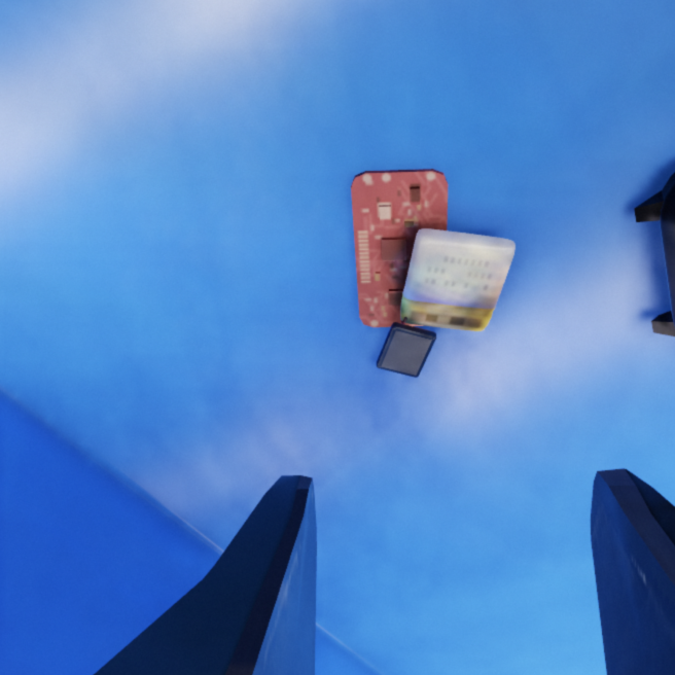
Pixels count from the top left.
### Under 140mm from my fingertips to the point at (83, 392)?
yes

### the move, not forward, that aims the claw at the point at (465, 622), in millimetres? Just the number. Positive means right and up.
(10, -70)

### From the gripper's perspective, how far above or below its aim is the point at (214, 282), in millimetres? Just the number. Positive means up.
33

### distance left right from fingers to the point at (214, 282), in millimetres? Just the number. Positive means right.
-42

### How far should the end effector advance along its axis to be level with the point at (465, 622), in millimetres? Just the number.
79

### How far to go forward till I'm level with the point at (214, 282), in millimetres? Just the number.
38

